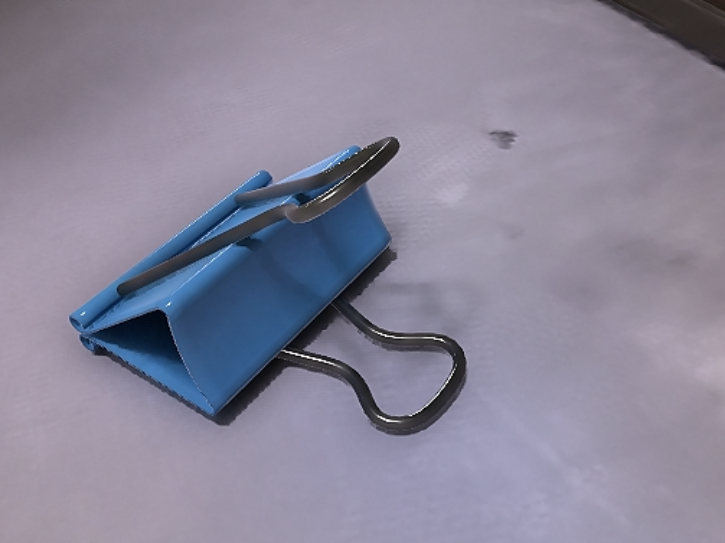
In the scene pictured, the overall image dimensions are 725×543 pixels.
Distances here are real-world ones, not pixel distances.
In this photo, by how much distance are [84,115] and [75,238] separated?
0.036 m

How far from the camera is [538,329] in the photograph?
0.132 meters

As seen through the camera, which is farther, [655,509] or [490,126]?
[490,126]

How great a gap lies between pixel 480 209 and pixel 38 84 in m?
0.094

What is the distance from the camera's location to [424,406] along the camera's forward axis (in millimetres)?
120

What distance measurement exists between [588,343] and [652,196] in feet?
0.123

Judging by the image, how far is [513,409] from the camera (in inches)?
4.80

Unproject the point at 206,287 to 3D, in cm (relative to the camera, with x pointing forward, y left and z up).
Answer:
(11.5, 1.9, -0.2)

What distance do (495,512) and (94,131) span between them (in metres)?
0.105

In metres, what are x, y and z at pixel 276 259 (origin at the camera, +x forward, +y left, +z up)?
(0.125, 0.012, 0.002)

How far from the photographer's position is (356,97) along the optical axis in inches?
7.06

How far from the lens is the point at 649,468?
4.50 inches

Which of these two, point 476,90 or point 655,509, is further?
point 476,90

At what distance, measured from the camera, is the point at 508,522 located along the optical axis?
0.360ft

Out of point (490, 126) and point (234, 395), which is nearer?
point (234, 395)

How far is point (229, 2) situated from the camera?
0.689 feet

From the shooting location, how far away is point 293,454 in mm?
118
